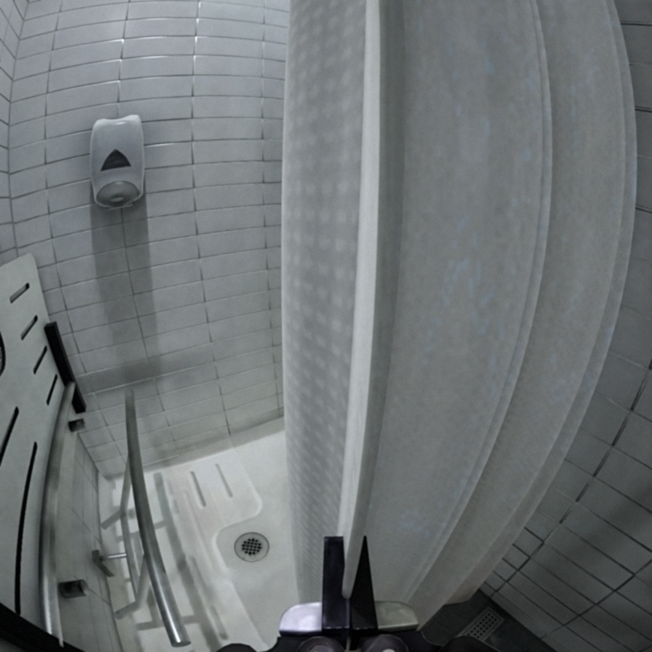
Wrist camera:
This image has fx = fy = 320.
From the camera's point of view, is the point at (582,443) or the point at (224,619) farther away? the point at (224,619)
Which one is deeper in the image, the point at (600,276) or the point at (333,524)? the point at (600,276)
Does the point at (137,259) lie beyond 0.42 m of the camera? yes
what depth is the point at (511,120) at 0.100 m
Estimate depth: the point at (476,221). 0.121 m
I need the actual distance from the point at (137,259) to the point at (511,120), not the on-screen one. 0.985 m
